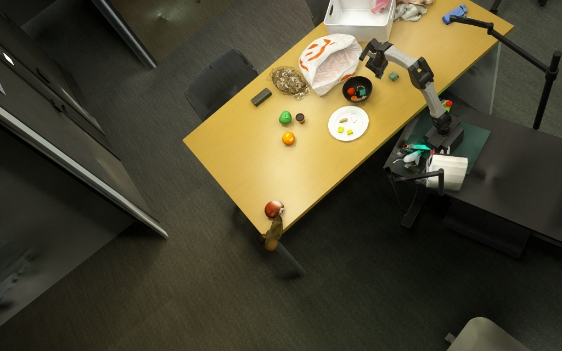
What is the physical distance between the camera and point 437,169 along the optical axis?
2549 millimetres

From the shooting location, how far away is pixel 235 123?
10.126ft

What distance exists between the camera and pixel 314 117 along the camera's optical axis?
116.02 inches

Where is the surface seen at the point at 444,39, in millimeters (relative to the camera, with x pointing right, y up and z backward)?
(940, 782, -2928)

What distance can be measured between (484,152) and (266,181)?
1.18m

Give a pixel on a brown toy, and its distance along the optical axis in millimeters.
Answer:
(274, 230), 2637 millimeters

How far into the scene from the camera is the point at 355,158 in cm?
275.5

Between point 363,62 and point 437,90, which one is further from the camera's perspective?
point 363,62

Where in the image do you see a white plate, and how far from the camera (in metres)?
(360, 116), 2.854 metres

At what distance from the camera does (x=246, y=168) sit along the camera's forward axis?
9.592 ft

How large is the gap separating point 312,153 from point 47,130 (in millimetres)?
1586

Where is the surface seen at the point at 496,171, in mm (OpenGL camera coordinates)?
(1117, 21, -2645)

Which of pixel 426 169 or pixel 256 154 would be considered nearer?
pixel 426 169

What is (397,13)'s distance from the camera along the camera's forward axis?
3.08 meters

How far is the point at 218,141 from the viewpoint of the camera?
306.6 centimetres

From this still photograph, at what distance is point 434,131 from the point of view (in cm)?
267.4

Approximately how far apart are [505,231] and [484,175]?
57.3cm

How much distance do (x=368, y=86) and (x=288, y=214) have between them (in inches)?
34.29

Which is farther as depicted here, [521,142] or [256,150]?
[256,150]

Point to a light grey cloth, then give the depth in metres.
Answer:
(410, 13), 3.029 metres

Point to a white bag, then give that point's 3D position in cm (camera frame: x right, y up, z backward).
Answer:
[333, 51], at (30.7, 72.1, -295.9)
